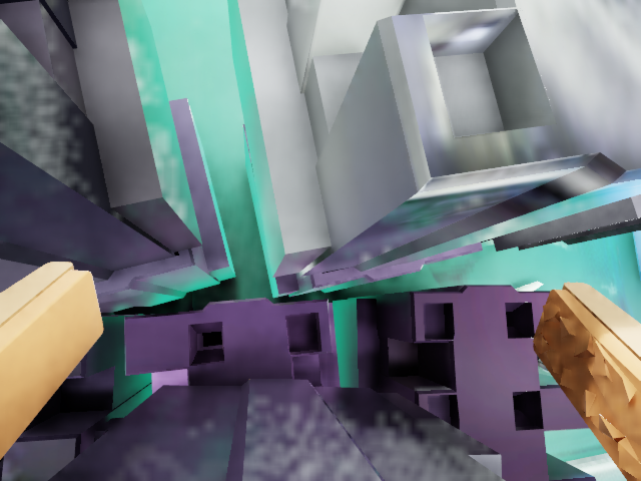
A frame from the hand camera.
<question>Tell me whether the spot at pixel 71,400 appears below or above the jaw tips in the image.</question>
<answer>below</answer>
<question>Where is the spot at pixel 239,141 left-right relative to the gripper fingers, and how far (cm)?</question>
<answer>left 6.4 cm</answer>
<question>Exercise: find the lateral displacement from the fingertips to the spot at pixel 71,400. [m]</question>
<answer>left 0.114 m</answer>
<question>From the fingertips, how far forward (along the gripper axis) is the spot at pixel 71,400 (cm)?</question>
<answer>7.9 cm</answer>
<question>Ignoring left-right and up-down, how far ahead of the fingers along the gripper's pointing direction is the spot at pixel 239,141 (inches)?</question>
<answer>10.0 in</answer>
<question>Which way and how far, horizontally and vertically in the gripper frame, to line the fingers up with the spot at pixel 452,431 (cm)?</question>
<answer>right 3.8 cm / down 5.9 cm</answer>
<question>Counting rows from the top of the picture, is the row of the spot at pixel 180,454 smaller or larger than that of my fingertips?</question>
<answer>larger</answer>
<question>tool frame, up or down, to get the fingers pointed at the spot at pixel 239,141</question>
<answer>down</answer>
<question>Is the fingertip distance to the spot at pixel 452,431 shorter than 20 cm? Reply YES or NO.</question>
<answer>YES</answer>
